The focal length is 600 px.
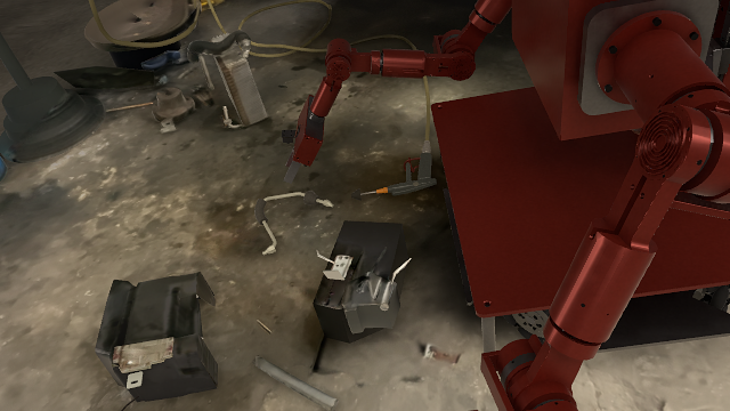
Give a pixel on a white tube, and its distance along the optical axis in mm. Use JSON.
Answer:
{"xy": [307, 196], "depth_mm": 1477}

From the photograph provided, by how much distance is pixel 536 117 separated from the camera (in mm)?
1207

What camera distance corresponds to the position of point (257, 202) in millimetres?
1504

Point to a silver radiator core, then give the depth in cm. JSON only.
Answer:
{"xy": [228, 45], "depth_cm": 171.8}

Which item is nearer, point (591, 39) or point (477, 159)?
point (591, 39)

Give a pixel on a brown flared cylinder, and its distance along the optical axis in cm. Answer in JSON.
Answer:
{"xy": [169, 109], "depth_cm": 192.6}

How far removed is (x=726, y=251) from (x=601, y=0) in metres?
0.45

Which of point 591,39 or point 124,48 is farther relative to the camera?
point 124,48

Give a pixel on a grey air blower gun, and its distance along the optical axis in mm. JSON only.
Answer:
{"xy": [424, 182], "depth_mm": 1494}

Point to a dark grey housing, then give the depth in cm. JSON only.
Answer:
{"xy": [162, 346], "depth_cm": 113.2}

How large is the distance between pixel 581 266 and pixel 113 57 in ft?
6.83

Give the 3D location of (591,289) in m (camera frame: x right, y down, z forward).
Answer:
(0.225, 0.083, 0.600)

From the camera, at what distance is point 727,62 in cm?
85.3

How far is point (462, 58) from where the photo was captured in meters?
1.28

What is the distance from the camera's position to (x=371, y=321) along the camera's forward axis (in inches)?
44.14

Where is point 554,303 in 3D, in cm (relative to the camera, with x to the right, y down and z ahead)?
(20.2, 10.4, 64.3)

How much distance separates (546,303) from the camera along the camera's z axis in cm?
88.4

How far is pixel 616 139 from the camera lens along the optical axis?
1.12 m

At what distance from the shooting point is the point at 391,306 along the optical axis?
1108mm

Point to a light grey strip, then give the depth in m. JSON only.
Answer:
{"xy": [326, 402], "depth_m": 1.106}

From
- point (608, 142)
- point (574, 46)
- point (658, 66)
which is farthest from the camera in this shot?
point (608, 142)

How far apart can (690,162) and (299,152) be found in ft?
2.95

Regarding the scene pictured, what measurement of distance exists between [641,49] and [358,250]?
2.250 ft
